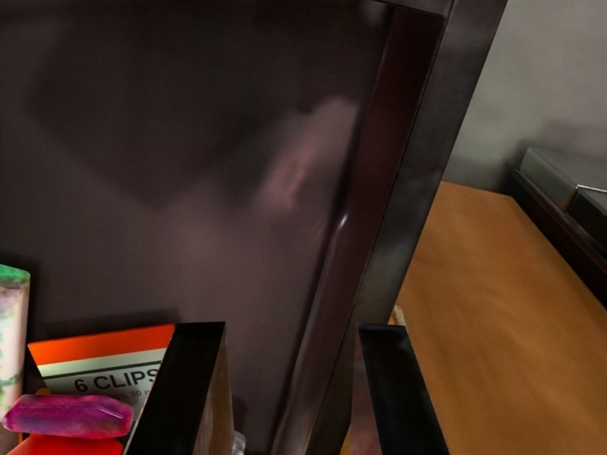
What's the camera depth reading for the purple clip at (44,418)? I need it in mm. Answer in JSON.
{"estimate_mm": 247}
how much further forward from fingertips to pixel (274,308)
I need it in mm. Answer in JSON.
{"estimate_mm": 165}
Relative to the hand, does pixel (274,308) fall on the left or right? Answer in JSON.
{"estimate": "left"}
